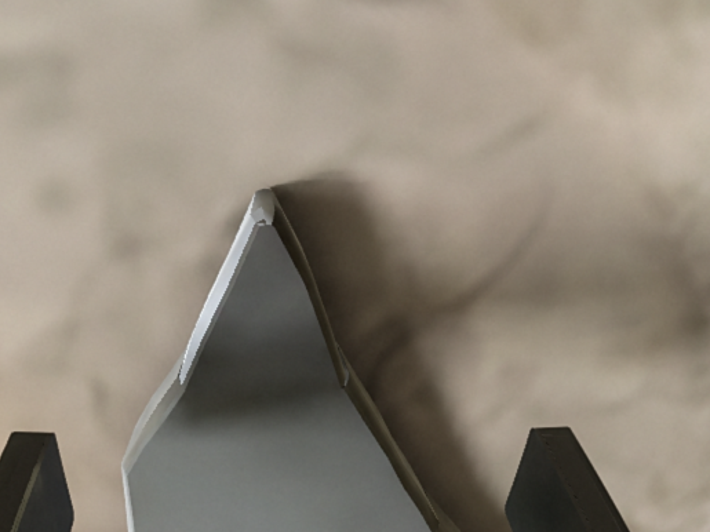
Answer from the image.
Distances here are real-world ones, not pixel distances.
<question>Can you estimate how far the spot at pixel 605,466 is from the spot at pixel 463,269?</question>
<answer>4 inches</answer>
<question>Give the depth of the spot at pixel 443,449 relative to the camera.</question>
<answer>6 inches</answer>
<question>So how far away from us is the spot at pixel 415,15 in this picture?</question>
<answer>4 inches</answer>
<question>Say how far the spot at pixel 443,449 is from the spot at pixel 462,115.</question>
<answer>3 inches</answer>
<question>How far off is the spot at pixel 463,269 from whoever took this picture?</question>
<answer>5 inches</answer>
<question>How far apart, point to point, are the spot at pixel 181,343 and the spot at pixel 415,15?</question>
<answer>3 inches</answer>
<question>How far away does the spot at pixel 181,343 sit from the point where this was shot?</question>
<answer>5 inches</answer>
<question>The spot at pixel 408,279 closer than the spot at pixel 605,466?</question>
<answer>Yes</answer>
